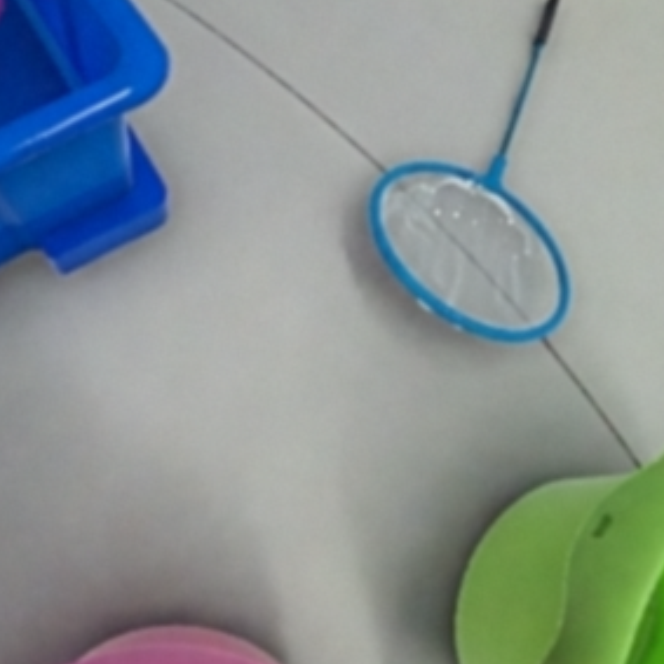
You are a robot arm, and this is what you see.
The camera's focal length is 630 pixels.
is the green bucket at <651, 639> closer than 30 cm to the camera yep
which one is more distant pixel <163, 491> or pixel <385, 322> Pixel <385, 322> is farther.
Find the distance between the blue fish net at <463, 275> and the camera. That's 21.3 cm.
I'd like the distance from the camera to pixel <275, 296>. Estimated at 20.4 cm.
please estimate depth for pixel <55, 404> It's about 18.1 cm away.
What depth does the camera see pixel <543, 97> at? It's about 25.0 cm away.
What is the distance between the camera and pixel <397, 409>? Depth: 20.4 cm.
is pixel <242, 594> closer than 30 cm to the camera yep
